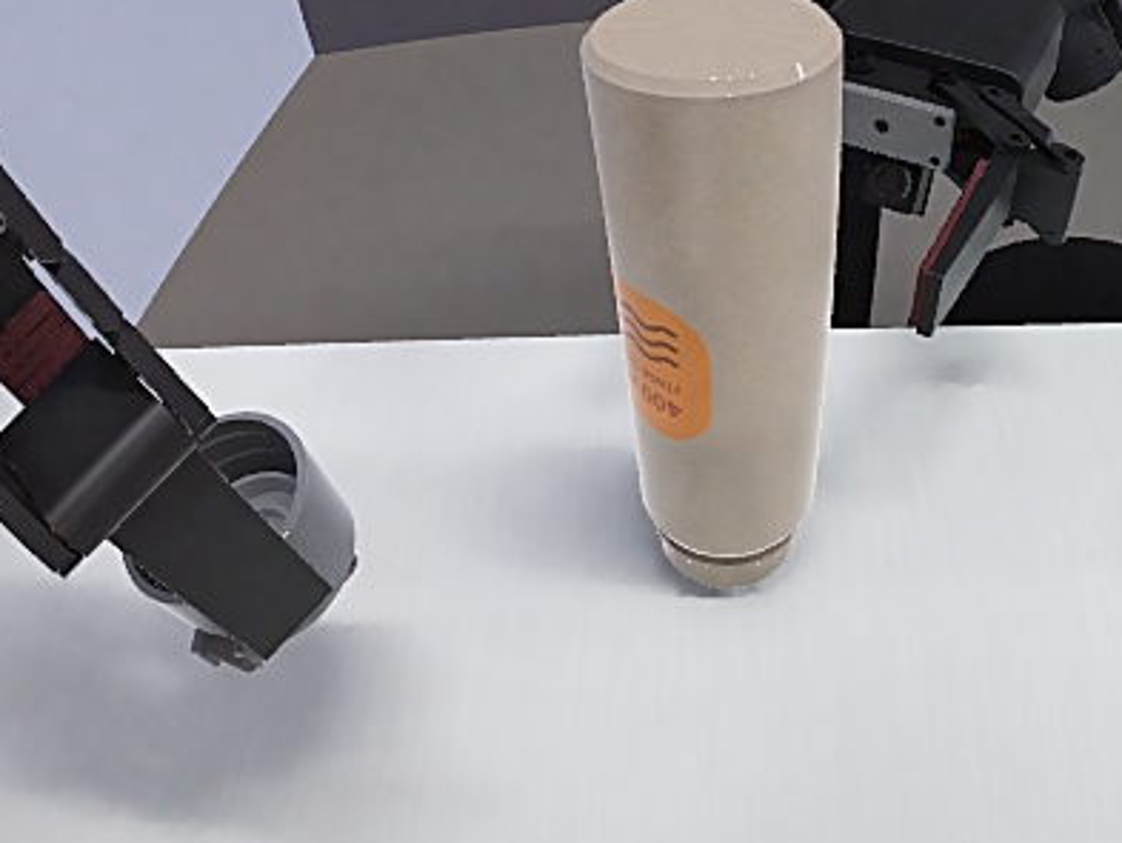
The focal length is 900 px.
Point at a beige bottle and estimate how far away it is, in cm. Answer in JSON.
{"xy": [678, 195], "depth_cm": 18.1}
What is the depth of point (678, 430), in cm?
23.4
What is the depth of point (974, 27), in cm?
31.7
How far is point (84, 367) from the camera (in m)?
0.129
